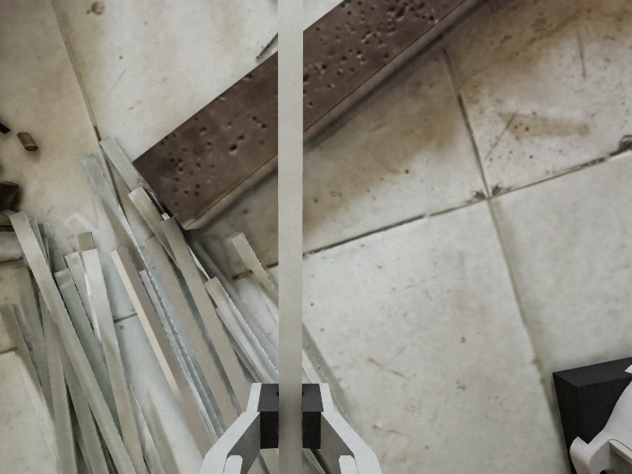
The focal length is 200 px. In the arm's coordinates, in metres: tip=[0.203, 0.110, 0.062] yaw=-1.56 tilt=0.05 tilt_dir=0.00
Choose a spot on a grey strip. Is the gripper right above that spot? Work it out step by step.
Grey strip: at (254, 268)
Where the gripper would land: (290, 329)
Gap right in the picture ~ -0.030 m
Gap up in the picture ~ 0.051 m
Picture right, in the arm's axes = (cos(yaw), sin(yaw)) = (cos(-1.56), sin(-1.56)) = (0.011, -1.000)
Picture up, in the arm's axes = (-sin(yaw), cos(yaw)) = (1.000, 0.011)
Move = gap right * picture right + gap up * picture up = -0.030 * (0.011, -1.000) + 0.051 * (1.000, 0.011) = (0.051, 0.031) m
Goal = tip + move = (0.203, 0.110) + (0.051, 0.031) = (0.254, 0.141) m
Length of the move = sqrt(0.051**2 + 0.031**2) = 0.060 m
Lined up (within 0.02 m)? 0.060 >= 0.02, so no
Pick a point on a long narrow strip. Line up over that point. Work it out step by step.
Long narrow strip: at (76, 318)
Where the gripper would land: (290, 329)
Gap right in the picture ~ -0.175 m
Gap up in the picture ~ 0.012 m
Picture right, in the arm's axes = (cos(yaw), sin(yaw)) = (cos(-1.56), sin(-1.56)) = (0.011, -1.000)
Picture up, in the arm's axes = (-sin(yaw), cos(yaw)) = (1.000, 0.011)
Move = gap right * picture right + gap up * picture up = -0.175 * (0.011, -1.000) + 0.012 * (1.000, 0.011) = (0.010, 0.175) m
Goal = tip + move = (0.203, 0.110) + (0.010, 0.175) = (0.213, 0.285) m
Length of the move = sqrt(0.010**2 + 0.175**2) = 0.175 m
Lined up before the move (within 0.02 m)? 0.175 >= 0.02, so no
